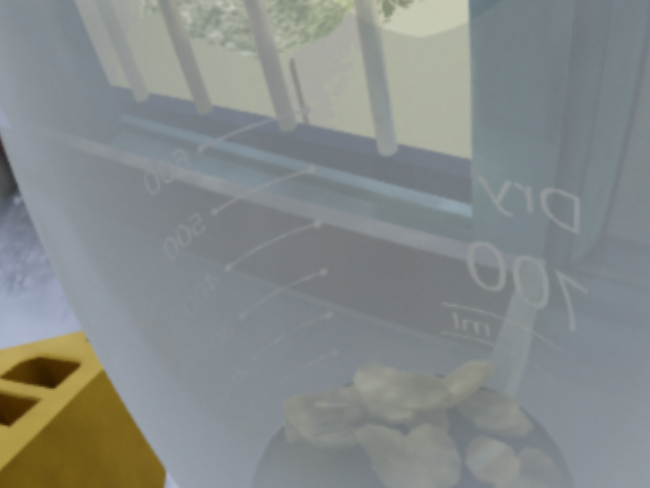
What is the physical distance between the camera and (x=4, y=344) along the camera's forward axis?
0.296m

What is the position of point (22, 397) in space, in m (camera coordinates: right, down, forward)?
(-0.042, 0.022, 0.067)

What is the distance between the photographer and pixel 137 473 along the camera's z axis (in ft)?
0.273

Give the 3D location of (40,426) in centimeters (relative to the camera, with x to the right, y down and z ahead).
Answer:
(-3.5, 2.3, 5.9)

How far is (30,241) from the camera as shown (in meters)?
0.353

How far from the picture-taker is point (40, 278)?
1.073ft

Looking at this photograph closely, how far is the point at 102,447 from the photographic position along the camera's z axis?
73mm

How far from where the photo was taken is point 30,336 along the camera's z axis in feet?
0.974

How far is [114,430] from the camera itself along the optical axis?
0.077 m

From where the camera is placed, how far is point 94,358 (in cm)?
7.9

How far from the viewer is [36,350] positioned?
8.1cm

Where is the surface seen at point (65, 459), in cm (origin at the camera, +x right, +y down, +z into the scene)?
(-3.4, 2.8, 6.3)
